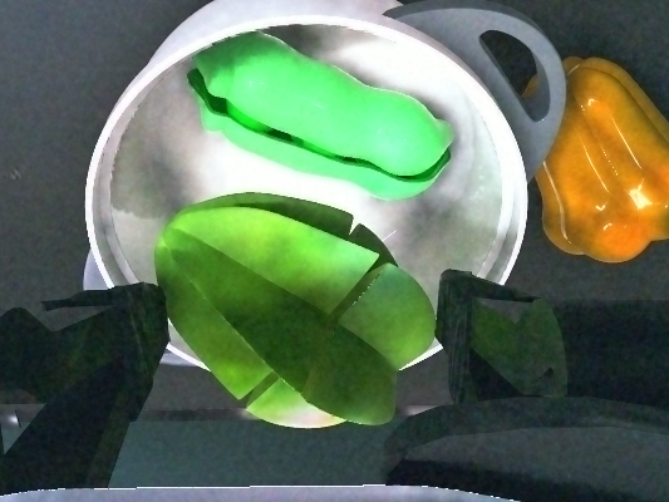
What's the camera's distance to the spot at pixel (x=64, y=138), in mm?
256 mm
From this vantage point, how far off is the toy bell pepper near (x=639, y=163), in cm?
22.6 cm
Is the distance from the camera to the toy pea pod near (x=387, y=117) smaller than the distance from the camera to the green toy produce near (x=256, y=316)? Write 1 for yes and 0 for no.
0
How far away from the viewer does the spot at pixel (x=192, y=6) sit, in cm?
23.3 cm
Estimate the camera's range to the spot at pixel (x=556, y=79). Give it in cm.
20.0 cm
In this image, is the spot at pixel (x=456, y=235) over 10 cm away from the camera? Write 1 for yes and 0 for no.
1
